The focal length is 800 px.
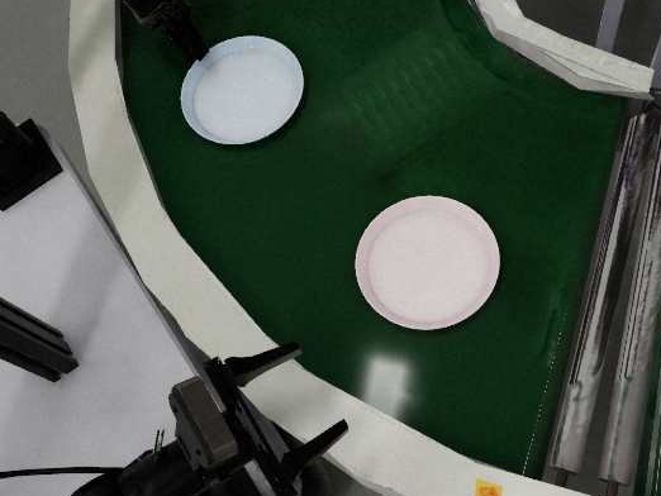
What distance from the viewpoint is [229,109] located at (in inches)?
45.37

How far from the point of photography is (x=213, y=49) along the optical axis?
3.869 feet

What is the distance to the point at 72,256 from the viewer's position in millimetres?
1116

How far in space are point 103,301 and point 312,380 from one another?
0.327 metres

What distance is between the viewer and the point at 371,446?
0.902 meters

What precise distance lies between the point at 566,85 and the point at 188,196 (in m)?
0.538

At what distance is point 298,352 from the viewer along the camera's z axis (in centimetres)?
82.6

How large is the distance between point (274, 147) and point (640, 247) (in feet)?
1.648

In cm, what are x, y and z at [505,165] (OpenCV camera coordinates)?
(23.1, -10.9, 104.9)

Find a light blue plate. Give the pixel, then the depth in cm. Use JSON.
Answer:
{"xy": [224, 110], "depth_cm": 115.3}

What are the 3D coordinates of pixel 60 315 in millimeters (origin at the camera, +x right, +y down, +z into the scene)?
(-366, 92, 1084)

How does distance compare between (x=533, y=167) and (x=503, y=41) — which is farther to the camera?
(x=503, y=41)

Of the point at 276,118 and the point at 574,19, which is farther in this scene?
the point at 574,19

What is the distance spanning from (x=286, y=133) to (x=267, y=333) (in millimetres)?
292

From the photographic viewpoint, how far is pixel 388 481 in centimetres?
88.4

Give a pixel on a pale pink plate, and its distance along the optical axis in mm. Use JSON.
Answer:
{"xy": [436, 272], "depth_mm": 1004}

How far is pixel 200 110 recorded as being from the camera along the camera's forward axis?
45.71 inches

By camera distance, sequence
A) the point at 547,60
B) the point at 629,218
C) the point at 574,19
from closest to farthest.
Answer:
the point at 629,218 < the point at 547,60 < the point at 574,19

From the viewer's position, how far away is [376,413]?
36.06 inches
